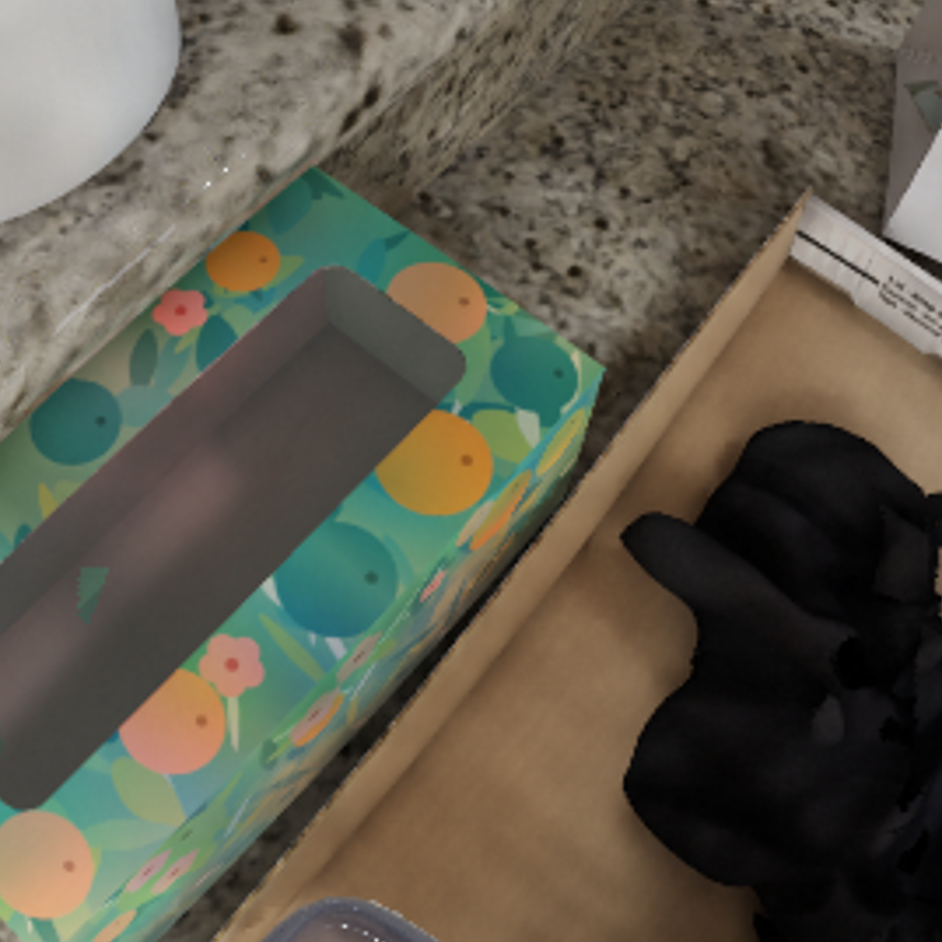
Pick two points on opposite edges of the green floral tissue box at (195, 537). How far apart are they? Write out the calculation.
True size ≈ 13.9 cm
Opposite edges: (52, 394), (372, 713)
Apparent size = sqrt((372 - 52)^2 + (713 - 394)^2) = 452 px
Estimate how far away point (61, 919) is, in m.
0.225
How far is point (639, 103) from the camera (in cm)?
46.7
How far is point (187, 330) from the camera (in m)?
0.299
